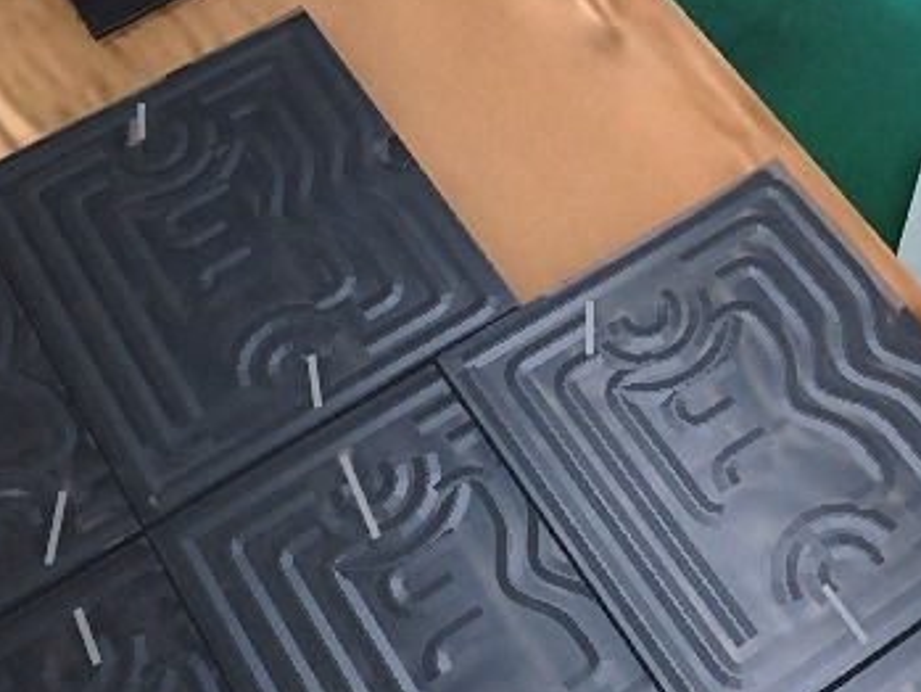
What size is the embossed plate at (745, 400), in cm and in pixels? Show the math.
Real size ≈ 7.9 cm
Edges: (620, 248), (902, 644)
Apparent size = √((902 − 620)² + (644 − 248)²) = 486 px
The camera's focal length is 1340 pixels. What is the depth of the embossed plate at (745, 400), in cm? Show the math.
Depth = focal length × real size / apparent size = 1340 × 7.9 / 486 = 21.8 cm
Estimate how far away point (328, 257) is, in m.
0.229
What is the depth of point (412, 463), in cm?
21.2
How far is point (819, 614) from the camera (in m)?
0.198
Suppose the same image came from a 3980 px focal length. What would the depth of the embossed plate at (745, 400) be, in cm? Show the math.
Depth = focal length × real size / apparent size = 3980 × 7.9 / 486 = 64.7 cm
